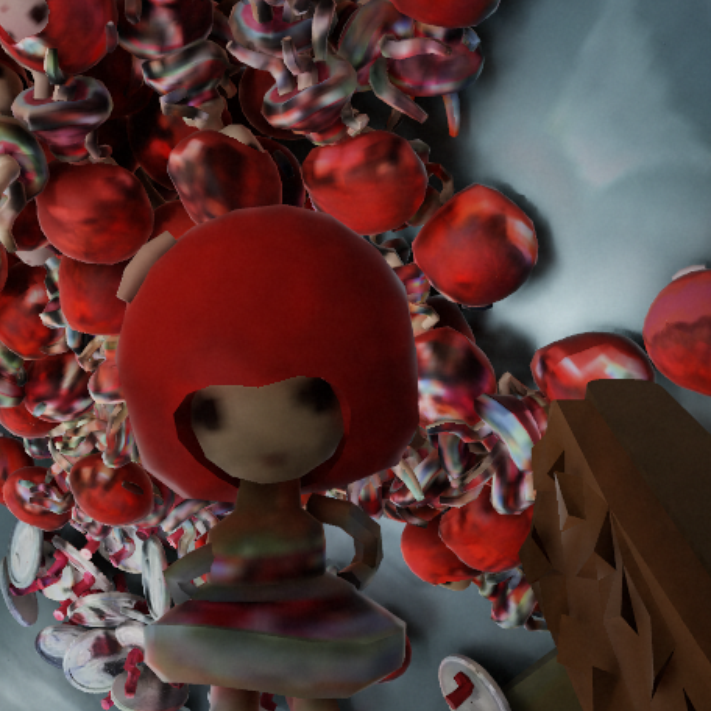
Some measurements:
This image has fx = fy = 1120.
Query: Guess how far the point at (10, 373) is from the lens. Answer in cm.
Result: Around 24.0 centimeters
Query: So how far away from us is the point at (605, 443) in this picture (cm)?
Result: Around 6.0 centimeters
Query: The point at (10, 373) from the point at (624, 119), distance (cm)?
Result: Around 13.7 centimeters
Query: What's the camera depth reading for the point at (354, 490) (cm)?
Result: Around 19.9 centimeters
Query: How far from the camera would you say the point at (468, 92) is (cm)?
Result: Around 20.2 centimeters
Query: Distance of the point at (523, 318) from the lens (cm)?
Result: Around 22.3 centimeters
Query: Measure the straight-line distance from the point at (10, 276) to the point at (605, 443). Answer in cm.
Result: Around 19.7 centimeters
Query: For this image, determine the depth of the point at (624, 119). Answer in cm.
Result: Around 19.1 centimeters
